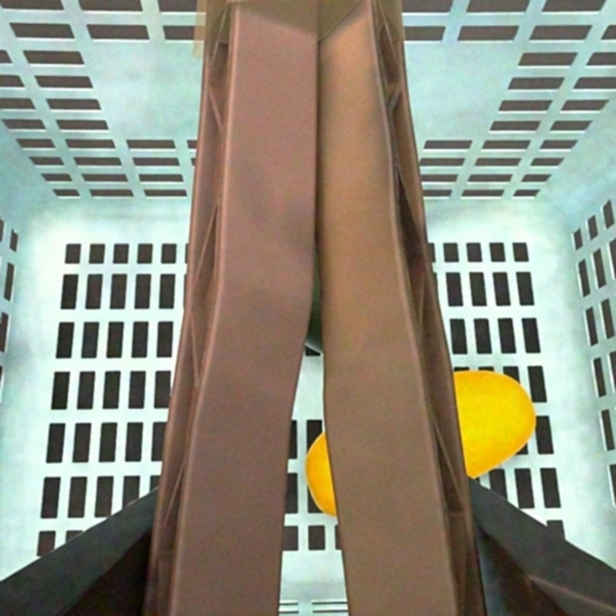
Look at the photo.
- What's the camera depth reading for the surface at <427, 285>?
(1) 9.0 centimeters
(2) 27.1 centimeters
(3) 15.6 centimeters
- (1)
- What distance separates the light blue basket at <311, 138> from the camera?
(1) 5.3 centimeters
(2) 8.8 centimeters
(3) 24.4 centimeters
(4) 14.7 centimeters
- (2)
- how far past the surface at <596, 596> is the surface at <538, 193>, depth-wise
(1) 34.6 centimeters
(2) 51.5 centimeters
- (1)
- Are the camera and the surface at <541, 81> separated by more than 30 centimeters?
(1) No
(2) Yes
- (2)
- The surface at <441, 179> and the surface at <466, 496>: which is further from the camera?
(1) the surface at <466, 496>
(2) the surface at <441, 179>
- (2)
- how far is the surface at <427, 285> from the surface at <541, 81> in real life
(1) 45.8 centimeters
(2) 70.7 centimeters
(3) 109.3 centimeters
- (1)
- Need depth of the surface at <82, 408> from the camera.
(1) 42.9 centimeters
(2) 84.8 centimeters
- (1)
